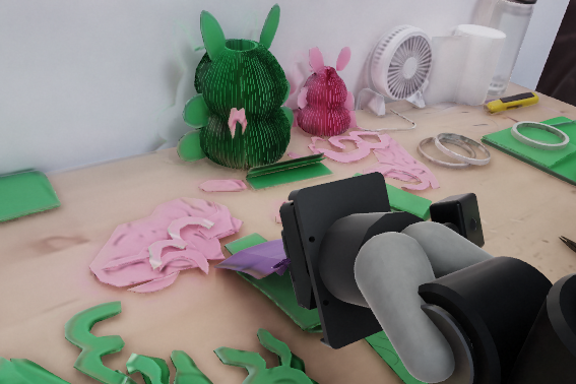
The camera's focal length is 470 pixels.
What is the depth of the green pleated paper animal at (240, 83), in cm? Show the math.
Real size ≈ 11.3 cm
Edge pixels: (195, 76), (289, 92)
Size in the image = √((289 - 195)² + (92 - 76)²) = 95 px
Depth = focal length × real size / size in the image = 470 × 11.3 / 95 = 55.9 cm
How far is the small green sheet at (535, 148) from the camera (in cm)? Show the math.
Real size ≈ 12.2 cm
Edge pixels: (483, 135), (565, 156)
Size in the image = √((565 - 483)² + (156 - 135)²) = 85 px
Depth = focal length × real size / size in the image = 470 × 12.2 / 85 = 67.5 cm
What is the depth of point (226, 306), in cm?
40.7
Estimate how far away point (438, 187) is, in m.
0.600
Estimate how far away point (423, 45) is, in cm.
74.6
